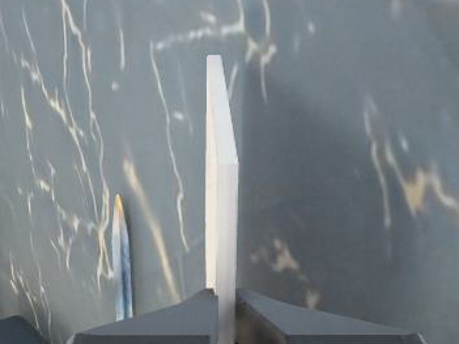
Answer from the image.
Prompt: Would the gripper still be short of the grey pen at (118, 262) after advancing 7.7 centimeters in the direction it points? Format: JSON
Response: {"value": true}

Prompt: Do you need to move left to be aligned with the grey pen at (118, 262)? Format: JSON
Response: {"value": true}

